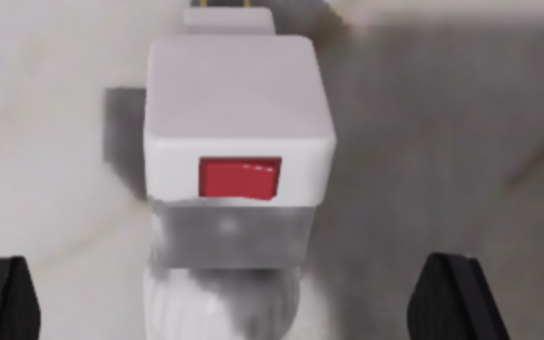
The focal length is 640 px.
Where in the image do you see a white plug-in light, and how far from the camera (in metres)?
(210, 145), 0.133 metres

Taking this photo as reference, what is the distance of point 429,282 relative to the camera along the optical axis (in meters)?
0.117

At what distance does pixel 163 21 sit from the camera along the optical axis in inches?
7.70

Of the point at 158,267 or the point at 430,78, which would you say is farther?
the point at 430,78

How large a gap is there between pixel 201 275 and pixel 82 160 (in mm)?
67

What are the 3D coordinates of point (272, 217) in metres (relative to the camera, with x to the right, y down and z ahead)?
(0.000, 0.011, 0.153)

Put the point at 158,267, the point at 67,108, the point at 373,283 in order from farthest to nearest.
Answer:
the point at 373,283 > the point at 67,108 > the point at 158,267

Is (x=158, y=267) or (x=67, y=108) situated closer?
(x=158, y=267)

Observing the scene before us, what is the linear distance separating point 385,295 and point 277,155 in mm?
134

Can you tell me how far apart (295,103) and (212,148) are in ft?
0.075

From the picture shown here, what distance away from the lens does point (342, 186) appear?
0.229 m

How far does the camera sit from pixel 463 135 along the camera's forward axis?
22.6 cm

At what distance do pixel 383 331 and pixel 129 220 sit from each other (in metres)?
0.111

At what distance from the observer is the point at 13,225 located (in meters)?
0.220

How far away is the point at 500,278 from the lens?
256mm

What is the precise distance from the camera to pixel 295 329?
0.256 metres

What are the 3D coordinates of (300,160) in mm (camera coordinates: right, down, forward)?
(6, -2, 138)

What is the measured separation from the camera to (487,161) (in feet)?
0.761
